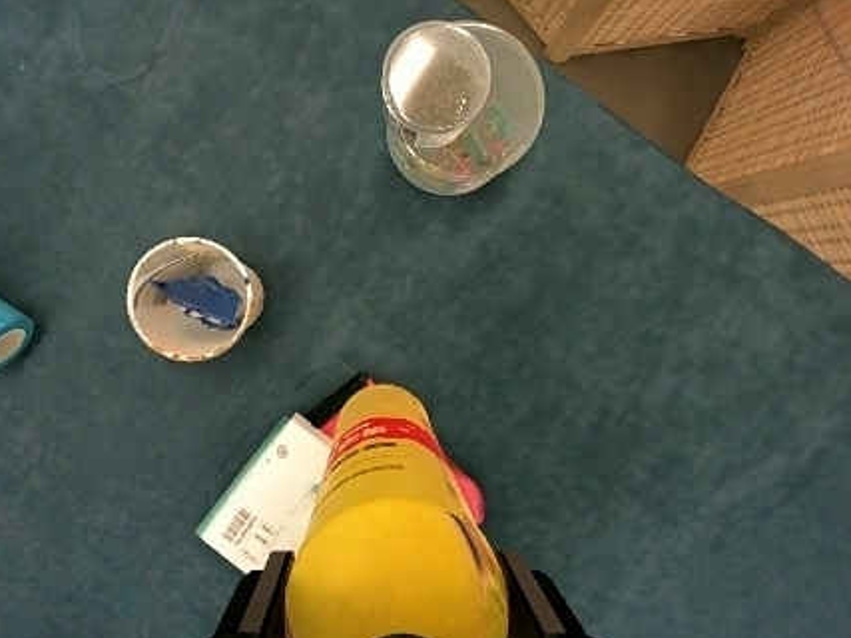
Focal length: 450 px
(1) What's nearer the fingertips, the clear plastic jar near 411,170 or the blue snack packet near 208,294?
[1] the blue snack packet [2] the clear plastic jar
Solution: [1]
